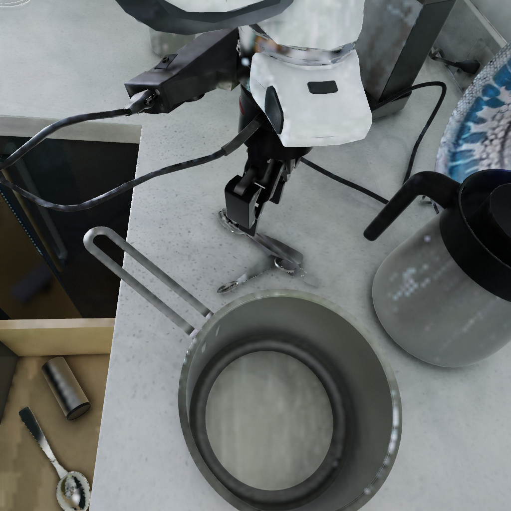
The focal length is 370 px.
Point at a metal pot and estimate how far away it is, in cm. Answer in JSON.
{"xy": [252, 420], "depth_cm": 35.9}
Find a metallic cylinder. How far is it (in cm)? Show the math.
Position in the image: (59, 372)
Edge pixels: (51, 359), (80, 415)
Size in the image = √((80 − 51)² + (415 − 359)²) = 63 px
Physical size ≈ 8.5 cm
Depth = focal length × physical size / size in the image = 370 × 8.5 / 63 = 49.9 cm
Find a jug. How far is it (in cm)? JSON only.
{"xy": [459, 299], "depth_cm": 33.7}
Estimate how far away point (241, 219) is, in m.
0.370
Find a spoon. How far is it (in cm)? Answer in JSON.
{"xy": [73, 494], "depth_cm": 44.5}
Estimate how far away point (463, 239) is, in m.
0.313
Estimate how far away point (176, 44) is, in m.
0.661
